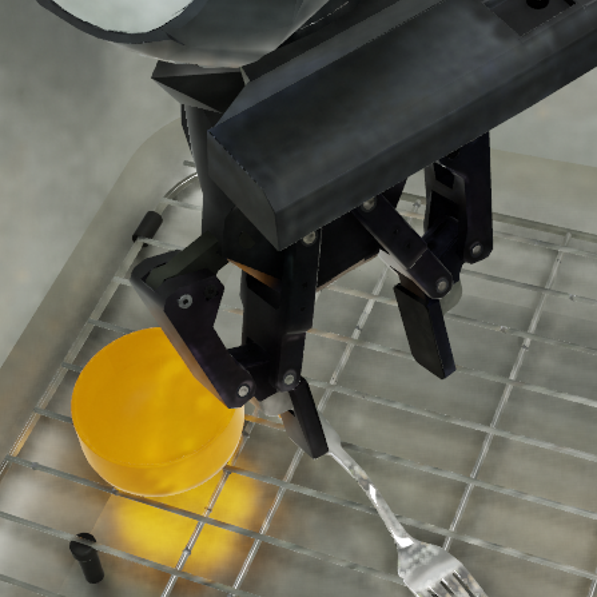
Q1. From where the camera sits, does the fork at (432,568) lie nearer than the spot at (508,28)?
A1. No

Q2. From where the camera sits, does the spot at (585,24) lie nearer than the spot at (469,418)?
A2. Yes

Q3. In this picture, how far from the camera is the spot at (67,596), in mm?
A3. Approximately 662 mm

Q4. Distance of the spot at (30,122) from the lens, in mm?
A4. Approximately 674 mm

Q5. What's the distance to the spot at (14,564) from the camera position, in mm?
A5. Approximately 671 mm

